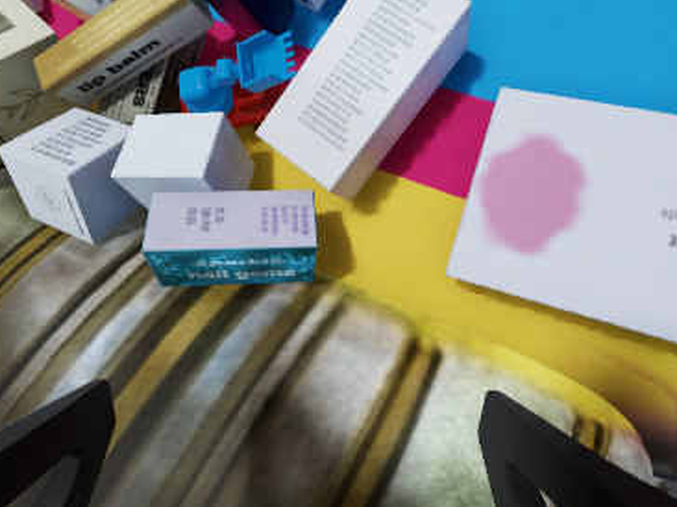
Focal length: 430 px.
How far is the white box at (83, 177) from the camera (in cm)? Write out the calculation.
Actual span ~ 5.7 cm
Opposite edges: (54, 118), (110, 230)
Apparent span = sqrt((110 - 54)**2 + (230 - 118)**2) = 125 px
Distance = focal length * actual span / apparent span = 430 * 5.7 / 125 = 19.6 cm
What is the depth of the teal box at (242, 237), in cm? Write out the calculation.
Actual span ~ 6.6 cm
Opposite edges: (144, 240), (317, 235)
Apparent span = sqrt((317 - 144)**2 + (240 - 235)**2) = 173 px
Distance = focal length * actual span / apparent span = 430 * 6.6 / 173 = 16.4 cm
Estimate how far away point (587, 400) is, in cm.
16.9
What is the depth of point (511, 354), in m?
0.179
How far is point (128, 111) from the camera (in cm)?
21.2
